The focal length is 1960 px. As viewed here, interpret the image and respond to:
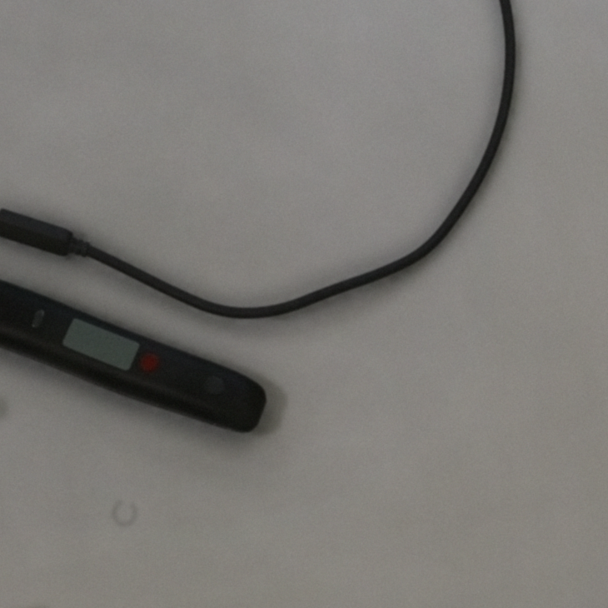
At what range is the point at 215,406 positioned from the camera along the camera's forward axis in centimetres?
72.8

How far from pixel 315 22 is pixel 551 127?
107 mm

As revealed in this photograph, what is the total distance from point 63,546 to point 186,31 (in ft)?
0.729

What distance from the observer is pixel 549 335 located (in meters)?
0.779

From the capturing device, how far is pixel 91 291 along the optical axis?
0.762 meters

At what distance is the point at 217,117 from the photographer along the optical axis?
31.31 inches

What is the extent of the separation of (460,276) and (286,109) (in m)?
0.099

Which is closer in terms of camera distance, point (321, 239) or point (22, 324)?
point (22, 324)

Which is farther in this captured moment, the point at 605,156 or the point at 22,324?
the point at 605,156

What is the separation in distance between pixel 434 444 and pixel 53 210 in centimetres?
17.5

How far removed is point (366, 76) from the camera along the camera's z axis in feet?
2.658

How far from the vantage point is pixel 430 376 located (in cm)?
76.7

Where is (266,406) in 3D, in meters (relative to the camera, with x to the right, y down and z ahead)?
(-0.014, 0.040, 0.754)

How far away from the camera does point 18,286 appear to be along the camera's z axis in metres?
0.743

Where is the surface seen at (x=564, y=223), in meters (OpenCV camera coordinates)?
(0.106, -0.033, 0.797)

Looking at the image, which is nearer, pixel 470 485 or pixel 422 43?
pixel 470 485

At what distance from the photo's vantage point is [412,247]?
785 millimetres
